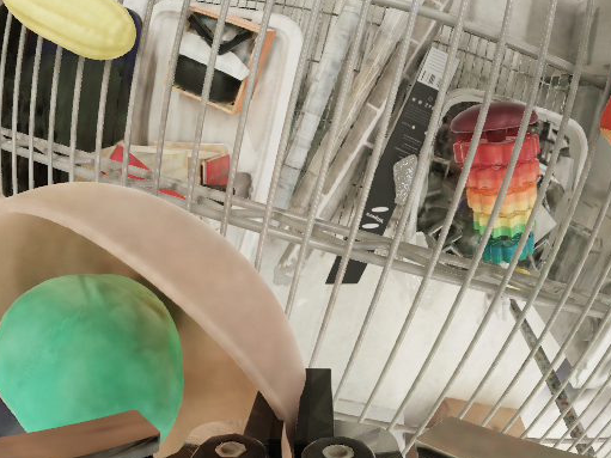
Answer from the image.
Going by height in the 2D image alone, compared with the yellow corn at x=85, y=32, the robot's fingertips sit lower.
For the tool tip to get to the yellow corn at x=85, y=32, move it 3.8 inches to the left, 5.2 inches up and 1.1 inches forward.
